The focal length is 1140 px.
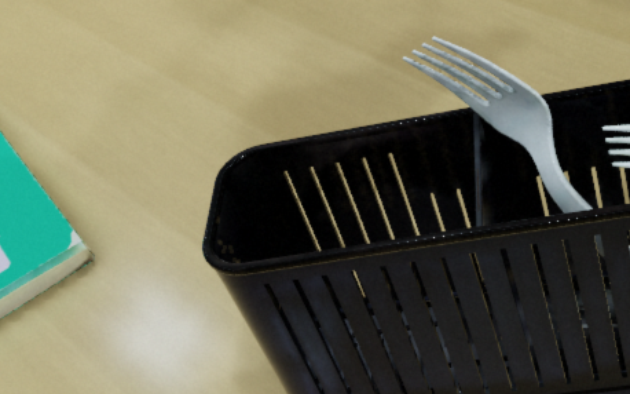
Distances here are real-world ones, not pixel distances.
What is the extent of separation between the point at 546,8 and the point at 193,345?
272mm

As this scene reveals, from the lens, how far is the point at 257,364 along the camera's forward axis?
1.623 ft

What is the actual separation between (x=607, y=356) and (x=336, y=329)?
96mm

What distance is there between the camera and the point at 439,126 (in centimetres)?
40.1

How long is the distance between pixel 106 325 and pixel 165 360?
44 mm

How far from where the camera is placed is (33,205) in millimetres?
605

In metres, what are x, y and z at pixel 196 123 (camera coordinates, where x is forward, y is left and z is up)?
(0.643, 0.066, 0.041)

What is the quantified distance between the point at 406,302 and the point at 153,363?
173 millimetres

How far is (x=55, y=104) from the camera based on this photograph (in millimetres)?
702

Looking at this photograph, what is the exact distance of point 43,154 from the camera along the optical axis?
665mm

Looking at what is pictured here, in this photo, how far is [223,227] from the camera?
0.402 meters

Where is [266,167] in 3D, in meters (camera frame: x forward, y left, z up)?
(0.422, 0.018, 0.011)

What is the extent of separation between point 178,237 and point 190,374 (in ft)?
0.304

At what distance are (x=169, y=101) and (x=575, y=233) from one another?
36.3 centimetres

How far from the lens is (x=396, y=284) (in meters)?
0.375

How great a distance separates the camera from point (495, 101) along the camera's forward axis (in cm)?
38.7

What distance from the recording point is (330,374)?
413 millimetres

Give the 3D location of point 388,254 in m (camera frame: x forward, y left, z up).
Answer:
(0.365, -0.024, -0.018)
